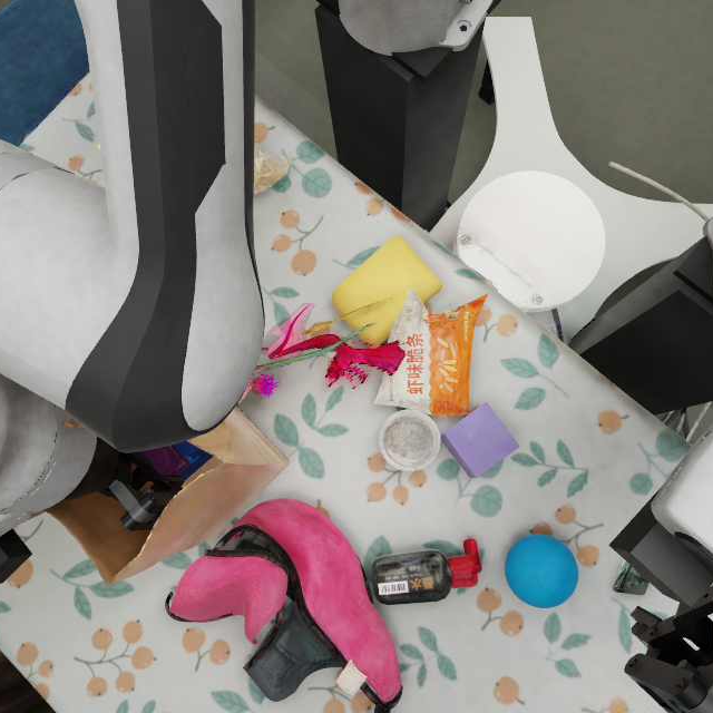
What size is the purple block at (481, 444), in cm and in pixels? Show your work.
Actual span ≈ 5.1 cm
Edge pixels: (462, 419), (496, 464)
Span in pixels = √((496 − 462)² + (464 − 419)²) = 56 px
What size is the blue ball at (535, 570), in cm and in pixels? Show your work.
Actual span ≈ 6.3 cm
Edge pixels: (504, 570), (578, 570)
Span in pixels = 578 − 504 = 74 px
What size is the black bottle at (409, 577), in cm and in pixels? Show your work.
Actual span ≈ 7.2 cm
Edge pixels: (373, 582), (451, 572)
Span in pixels = √((451 − 373)² + (582 − 572)²) = 79 px
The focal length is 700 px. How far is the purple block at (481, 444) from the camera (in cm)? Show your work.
Distance = focal length × actual span ÷ span in pixels = 700 × 5.1 ÷ 56 = 63.7 cm
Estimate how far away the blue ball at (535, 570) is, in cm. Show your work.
Distance = focal length × actual span ÷ span in pixels = 700 × 6.3 ÷ 74 = 59.6 cm
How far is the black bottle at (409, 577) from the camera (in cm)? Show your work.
Distance = focal length × actual span ÷ span in pixels = 700 × 7.2 ÷ 79 = 63.8 cm
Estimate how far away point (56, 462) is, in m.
0.365
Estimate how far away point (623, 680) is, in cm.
64.1
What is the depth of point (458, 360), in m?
0.677
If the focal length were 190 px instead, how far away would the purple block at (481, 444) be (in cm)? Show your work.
Distance = focal length × actual span ÷ span in pixels = 190 × 5.1 ÷ 56 = 17.3 cm
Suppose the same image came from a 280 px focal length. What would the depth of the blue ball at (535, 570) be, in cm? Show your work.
Distance = focal length × actual span ÷ span in pixels = 280 × 6.3 ÷ 74 = 23.8 cm
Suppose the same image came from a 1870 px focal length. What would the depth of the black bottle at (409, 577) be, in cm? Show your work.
Distance = focal length × actual span ÷ span in pixels = 1870 × 7.2 ÷ 79 = 170.4 cm
